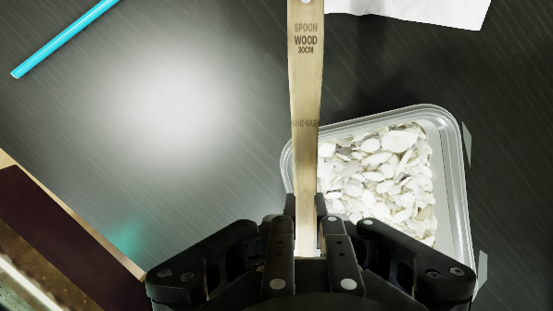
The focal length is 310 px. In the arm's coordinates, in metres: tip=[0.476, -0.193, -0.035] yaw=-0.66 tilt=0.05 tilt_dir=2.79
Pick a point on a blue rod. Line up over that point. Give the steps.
Blue rod: at (66, 33)
Spot straight below the gripper: (306, 177)
Offset right in the picture ≈ -0.211 m
Offset up in the picture ≈ 0.119 m
Picture right, in the arm's axes = (cos(yaw), sin(yaw)) = (cos(-0.66), sin(-0.66)) = (0.790, -0.613)
Picture up, in the arm's axes = (-sin(yaw), cos(yaw)) = (0.613, 0.790)
Move = offset right × picture right + offset up × picture up = -0.211 × (0.790, -0.613) + 0.119 × (0.613, 0.790) = (-0.094, 0.223) m
Target = tip + move = (0.476, -0.193) + (-0.094, 0.223) = (0.382, 0.030) m
Length of the move = √((-0.094)² + 0.223²) = 0.242 m
Already lined up (within 0.02 m)? 0.242 ≥ 0.02, so no
